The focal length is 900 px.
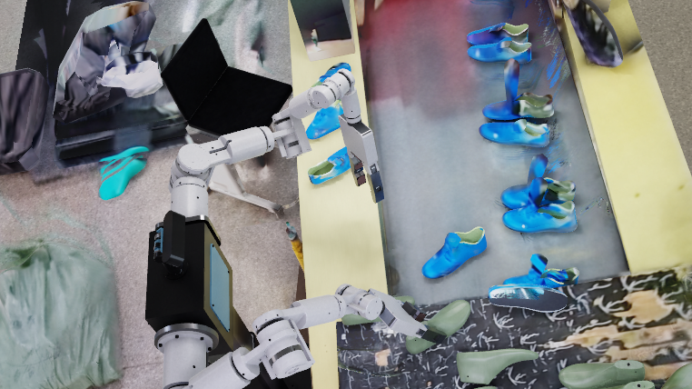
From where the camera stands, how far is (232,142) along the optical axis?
2.807 metres

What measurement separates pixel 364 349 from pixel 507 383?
46.5 centimetres

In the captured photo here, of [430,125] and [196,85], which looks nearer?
[430,125]

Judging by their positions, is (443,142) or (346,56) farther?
(346,56)

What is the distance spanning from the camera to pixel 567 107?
3356 mm

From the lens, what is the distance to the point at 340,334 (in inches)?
116.40

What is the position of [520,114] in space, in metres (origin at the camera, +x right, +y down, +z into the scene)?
(0.641, -0.294, 3.305)

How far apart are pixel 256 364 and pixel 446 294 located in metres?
0.939

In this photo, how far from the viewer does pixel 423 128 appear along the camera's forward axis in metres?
3.427

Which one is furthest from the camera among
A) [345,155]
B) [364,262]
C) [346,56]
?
[346,56]

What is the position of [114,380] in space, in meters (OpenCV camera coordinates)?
(-0.997, 0.801, 3.891)

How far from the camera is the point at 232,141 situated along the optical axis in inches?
110.62

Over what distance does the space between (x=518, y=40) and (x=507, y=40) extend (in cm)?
8.4

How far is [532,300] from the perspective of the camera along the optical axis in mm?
2841

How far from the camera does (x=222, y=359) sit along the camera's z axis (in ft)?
7.399

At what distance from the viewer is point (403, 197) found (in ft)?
10.728

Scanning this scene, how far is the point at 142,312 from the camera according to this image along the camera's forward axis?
4.066 meters

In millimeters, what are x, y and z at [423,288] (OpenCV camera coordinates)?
(263, 318, 3051)

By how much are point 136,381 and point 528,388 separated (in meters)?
1.860

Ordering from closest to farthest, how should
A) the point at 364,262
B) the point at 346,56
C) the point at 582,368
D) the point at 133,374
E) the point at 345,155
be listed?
1. the point at 582,368
2. the point at 364,262
3. the point at 345,155
4. the point at 346,56
5. the point at 133,374

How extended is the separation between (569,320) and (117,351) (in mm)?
2061

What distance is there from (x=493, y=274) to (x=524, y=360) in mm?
371

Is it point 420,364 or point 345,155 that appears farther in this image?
point 345,155
